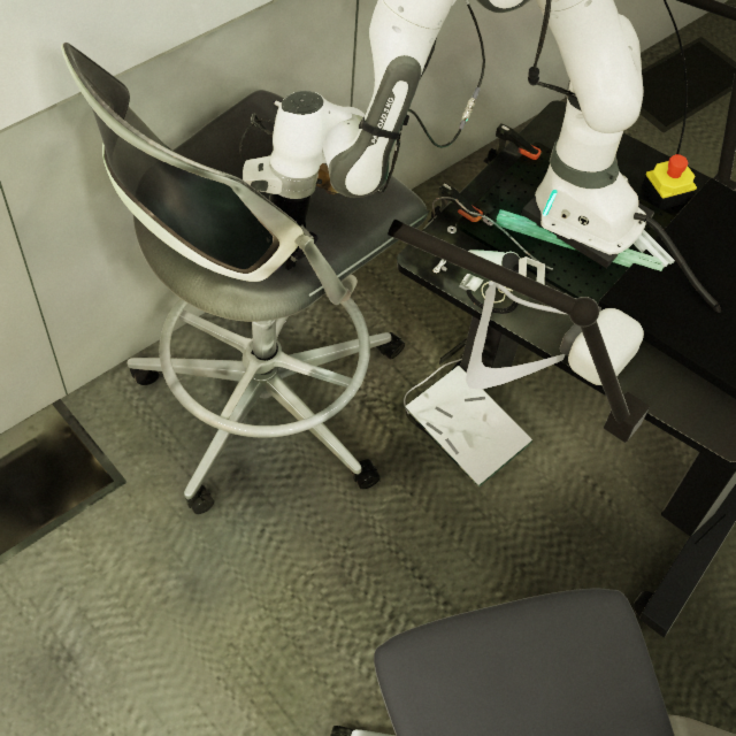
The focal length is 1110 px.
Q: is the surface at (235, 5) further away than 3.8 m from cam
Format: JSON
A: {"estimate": false}
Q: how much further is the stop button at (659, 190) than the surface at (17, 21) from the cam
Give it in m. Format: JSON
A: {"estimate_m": 0.3}
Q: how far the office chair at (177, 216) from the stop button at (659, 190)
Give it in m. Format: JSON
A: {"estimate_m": 1.0}
